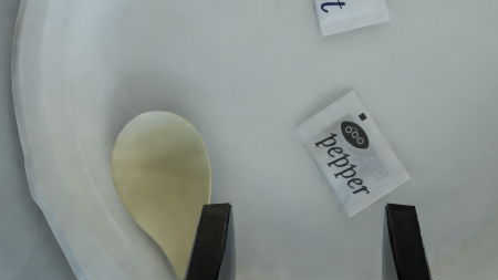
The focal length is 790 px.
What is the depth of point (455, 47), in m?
0.289
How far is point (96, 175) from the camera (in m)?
0.284
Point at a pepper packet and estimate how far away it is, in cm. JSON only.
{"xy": [354, 161], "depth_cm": 28.5}
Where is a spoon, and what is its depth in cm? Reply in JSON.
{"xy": [157, 151], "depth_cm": 29.5}
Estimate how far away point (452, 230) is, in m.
0.281
